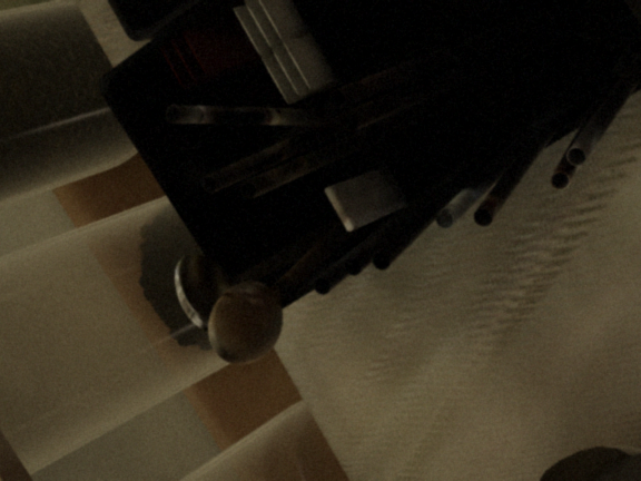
camera range to the grey rectangular block at pixel [382, 189]: 29.2 in
the point at [131, 447] camera depth: 49.0 in
depth reading for the dark red rectangular block at pixel [220, 42]: 31.4 in
distance camera to the point at [196, 145]: 33.2 in
the point at [423, 134] observed depth: 31.6 in
depth of the point at [292, 127]: 30.8 in
